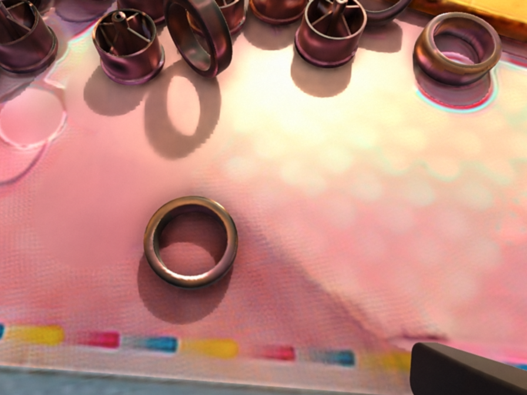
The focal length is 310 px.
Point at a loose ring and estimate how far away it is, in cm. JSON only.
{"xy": [160, 218], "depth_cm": 10.9}
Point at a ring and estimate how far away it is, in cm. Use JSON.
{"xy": [216, 63], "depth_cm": 11.9}
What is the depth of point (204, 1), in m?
0.11
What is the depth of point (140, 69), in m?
0.13
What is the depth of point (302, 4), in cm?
14.2
